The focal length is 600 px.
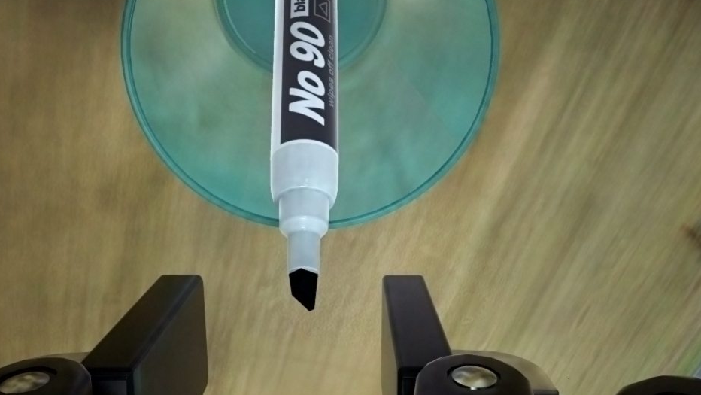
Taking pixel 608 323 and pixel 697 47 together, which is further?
pixel 608 323

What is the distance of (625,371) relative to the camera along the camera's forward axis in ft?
0.999

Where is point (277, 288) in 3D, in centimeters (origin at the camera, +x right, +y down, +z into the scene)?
(-3.1, 3.9, 25.4)

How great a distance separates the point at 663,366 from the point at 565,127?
156 mm

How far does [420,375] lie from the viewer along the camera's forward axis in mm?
62

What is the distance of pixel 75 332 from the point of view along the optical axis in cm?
25.4

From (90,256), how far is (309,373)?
0.112m

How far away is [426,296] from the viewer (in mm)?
93

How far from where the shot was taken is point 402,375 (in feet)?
0.227

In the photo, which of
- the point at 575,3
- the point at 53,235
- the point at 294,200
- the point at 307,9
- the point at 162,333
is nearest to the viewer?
the point at 162,333

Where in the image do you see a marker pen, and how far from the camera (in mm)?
(297, 101), 141 mm

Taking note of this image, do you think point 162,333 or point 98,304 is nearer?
point 162,333

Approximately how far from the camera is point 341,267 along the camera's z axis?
0.827ft

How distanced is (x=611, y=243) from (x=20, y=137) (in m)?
0.239

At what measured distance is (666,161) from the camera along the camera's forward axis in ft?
0.799

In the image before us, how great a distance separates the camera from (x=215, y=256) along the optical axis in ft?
0.795

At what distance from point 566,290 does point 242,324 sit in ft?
0.482

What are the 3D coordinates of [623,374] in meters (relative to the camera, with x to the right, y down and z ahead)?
(0.140, 0.091, 0.305)
